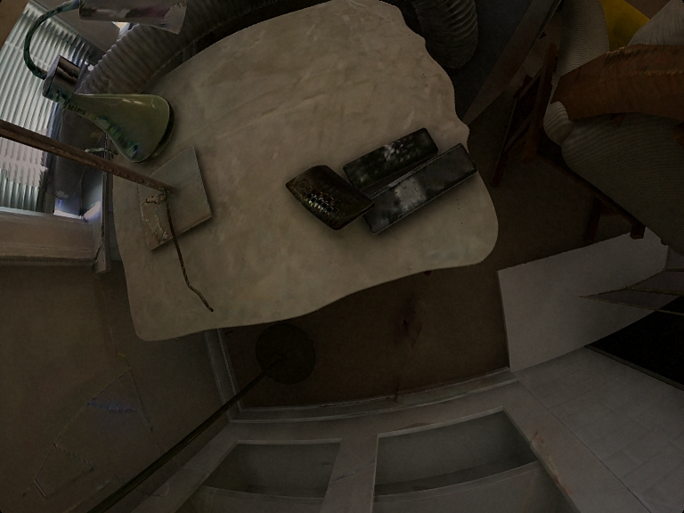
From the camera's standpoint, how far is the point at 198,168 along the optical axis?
445 mm

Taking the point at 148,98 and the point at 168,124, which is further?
the point at 168,124

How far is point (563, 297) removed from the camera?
2.824 ft

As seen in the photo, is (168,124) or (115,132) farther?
(168,124)

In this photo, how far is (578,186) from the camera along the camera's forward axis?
0.872 meters

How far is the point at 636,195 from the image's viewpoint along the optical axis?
0.338m

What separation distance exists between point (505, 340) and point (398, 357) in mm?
397

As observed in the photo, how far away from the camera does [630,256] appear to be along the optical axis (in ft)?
2.642

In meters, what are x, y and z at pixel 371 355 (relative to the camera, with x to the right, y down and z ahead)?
(0.104, 0.347, 0.984)

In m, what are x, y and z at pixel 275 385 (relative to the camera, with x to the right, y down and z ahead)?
(-0.255, 0.495, 1.036)

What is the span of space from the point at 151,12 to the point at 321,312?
0.953 m

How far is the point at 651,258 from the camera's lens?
78.0cm

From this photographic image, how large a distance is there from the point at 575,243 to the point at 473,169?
876 mm

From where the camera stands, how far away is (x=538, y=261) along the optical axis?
881 millimetres

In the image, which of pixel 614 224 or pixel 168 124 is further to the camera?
pixel 614 224

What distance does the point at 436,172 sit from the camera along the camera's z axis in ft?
1.229

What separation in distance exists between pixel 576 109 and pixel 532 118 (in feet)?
1.195
